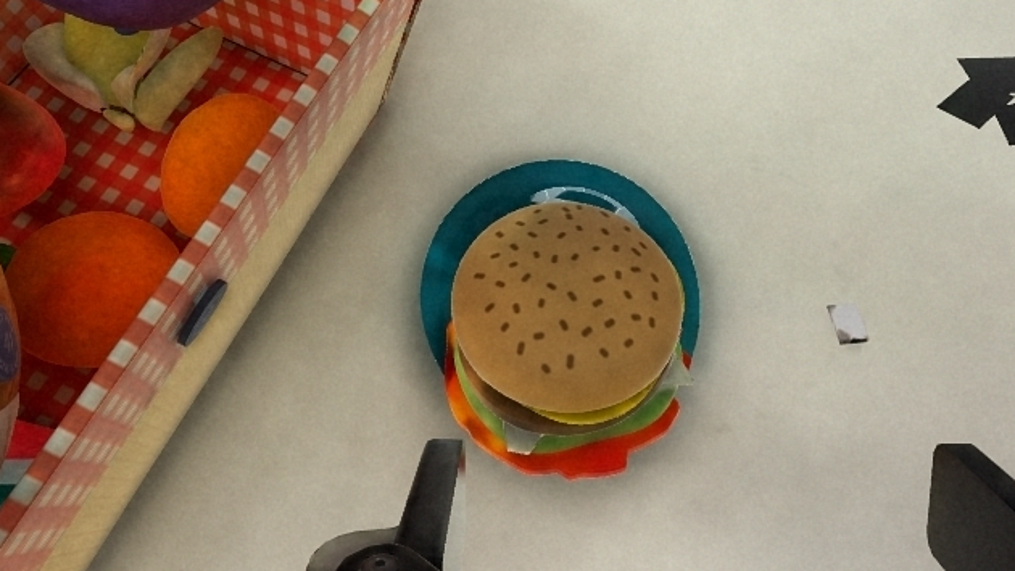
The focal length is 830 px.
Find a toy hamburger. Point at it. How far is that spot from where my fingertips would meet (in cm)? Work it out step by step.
Where the fingertips would meet: pixel (683, 456), depth ~ 16.6 cm
Toy hamburger: pixel (595, 360), depth ~ 21.5 cm
Forward = object depth - fingertip depth = 21.5 - 16.6 = 4.9 cm
Right of the fingertips ~ -1.6 cm
Down from the fingertips ~ -0.9 cm
Straight-line distance = sqrt(forward**2 + right**2 + down**2) = sqrt(4.9**2 + (-1.6)**2 + (-0.9)**2) = 5.2 cm
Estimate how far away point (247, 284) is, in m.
0.257
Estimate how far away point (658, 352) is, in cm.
22.2
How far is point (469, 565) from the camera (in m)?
0.259
